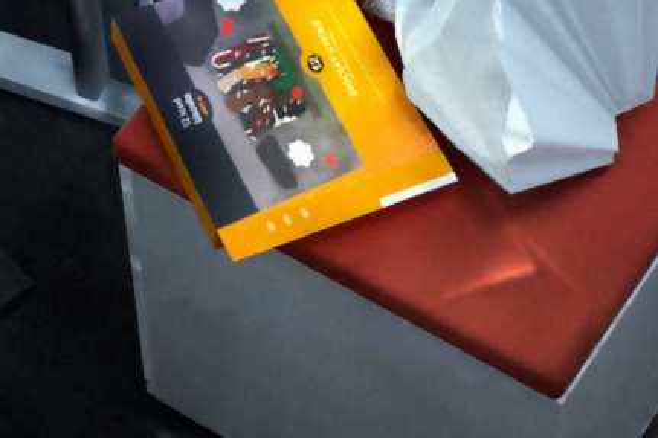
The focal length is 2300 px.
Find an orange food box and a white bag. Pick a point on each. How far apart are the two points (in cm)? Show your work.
Orange food box: at (280, 80), depth ≈ 246.7 cm
White bag: at (545, 98), depth ≈ 232.6 cm
Difference across the image ≈ 27.6 cm
Depth difference = 246.7 - 232.6 = 14.1 cm
Straight-line distance = sqrt(difference across the image^2 + depth difference^2) = sqrt(27.6^2 + 14.1^2) = 31.0 cm
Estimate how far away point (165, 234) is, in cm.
256.5
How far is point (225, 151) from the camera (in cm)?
241.1
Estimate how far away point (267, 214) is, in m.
2.365
